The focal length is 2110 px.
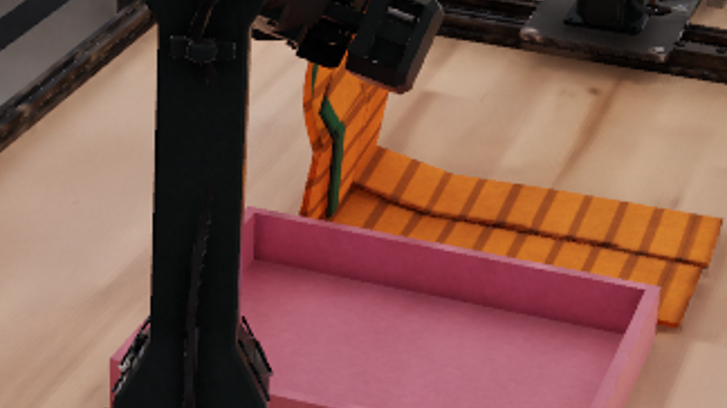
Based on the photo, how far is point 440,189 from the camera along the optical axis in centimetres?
151.2

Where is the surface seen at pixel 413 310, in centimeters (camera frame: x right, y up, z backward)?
(3.3, -6.9, -136.4)

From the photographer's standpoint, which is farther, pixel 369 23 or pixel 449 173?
pixel 449 173

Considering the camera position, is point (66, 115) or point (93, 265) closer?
point (93, 265)

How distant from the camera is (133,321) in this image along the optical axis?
4.407 feet

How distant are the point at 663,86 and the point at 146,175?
0.454 meters

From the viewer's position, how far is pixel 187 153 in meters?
0.912

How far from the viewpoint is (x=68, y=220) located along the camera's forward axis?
1465 mm

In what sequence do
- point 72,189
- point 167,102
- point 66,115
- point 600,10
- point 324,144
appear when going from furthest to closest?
point 600,10
point 66,115
point 72,189
point 324,144
point 167,102

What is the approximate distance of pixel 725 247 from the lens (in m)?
1.475

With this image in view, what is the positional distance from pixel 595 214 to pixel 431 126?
0.195m

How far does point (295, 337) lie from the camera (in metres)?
1.326

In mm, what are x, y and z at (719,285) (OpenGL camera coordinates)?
(239, -55, -1424)

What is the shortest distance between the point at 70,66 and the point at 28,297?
1.116 ft

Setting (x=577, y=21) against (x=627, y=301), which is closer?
(x=627, y=301)

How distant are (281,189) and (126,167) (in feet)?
0.385

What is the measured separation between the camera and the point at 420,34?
4.158 ft

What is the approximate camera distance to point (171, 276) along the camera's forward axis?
930 mm

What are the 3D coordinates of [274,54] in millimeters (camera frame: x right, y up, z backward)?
(-74, 124, -1753)

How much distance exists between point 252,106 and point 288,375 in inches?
16.35

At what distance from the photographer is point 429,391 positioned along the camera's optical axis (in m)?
1.276

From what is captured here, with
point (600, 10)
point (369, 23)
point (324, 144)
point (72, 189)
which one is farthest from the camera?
point (600, 10)

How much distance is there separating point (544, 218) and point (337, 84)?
18.4 centimetres
